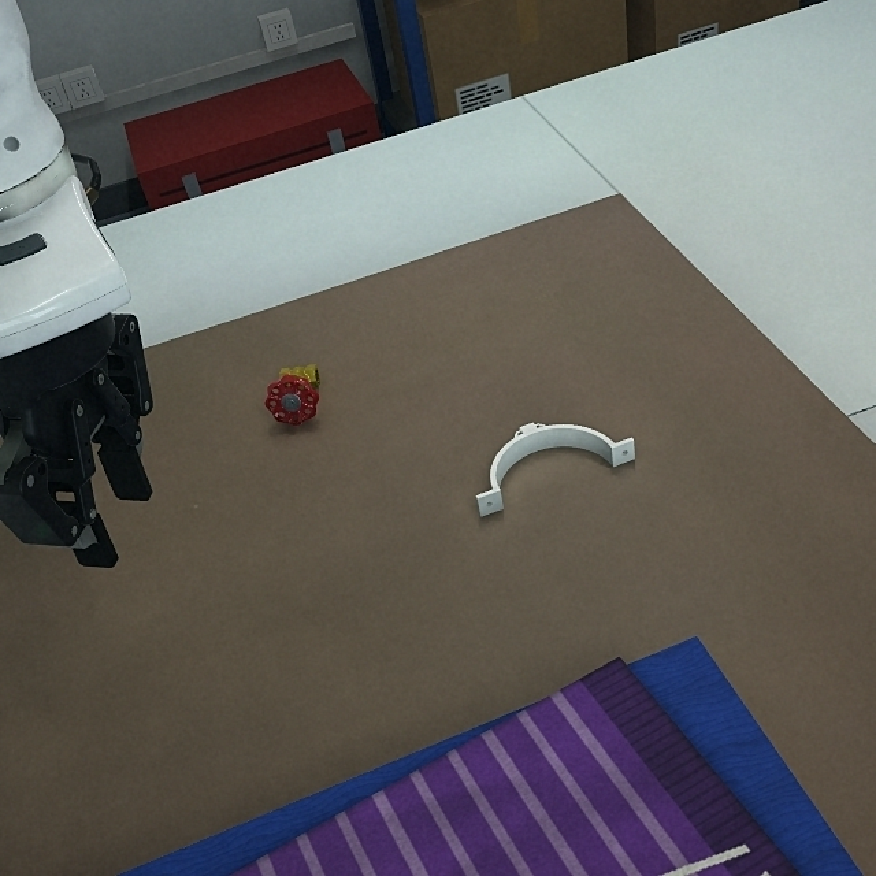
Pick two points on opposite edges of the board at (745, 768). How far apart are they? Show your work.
Actual size ≈ 3.9 cm
Edge pixels: (726, 785), (773, 746)
Size in pixels = sqrt((773 - 726)^2 + (785 - 746)^2) = 61 px
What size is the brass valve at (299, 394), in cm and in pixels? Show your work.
Actual size ≈ 5.2 cm
Edge pixels: (267, 391), (318, 396)
Size in pixels = sqrt((318 - 267)^2 + (396 - 391)^2) = 51 px
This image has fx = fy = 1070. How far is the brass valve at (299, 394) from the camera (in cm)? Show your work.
Depth = focal length * actual size / size in pixels = 1070 * 5.2 / 51 = 109.1 cm
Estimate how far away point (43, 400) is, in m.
0.505
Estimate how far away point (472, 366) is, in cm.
111.4
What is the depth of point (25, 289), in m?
0.417
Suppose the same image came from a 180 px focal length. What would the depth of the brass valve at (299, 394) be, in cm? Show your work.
Depth = focal length * actual size / size in pixels = 180 * 5.2 / 51 = 18.4 cm
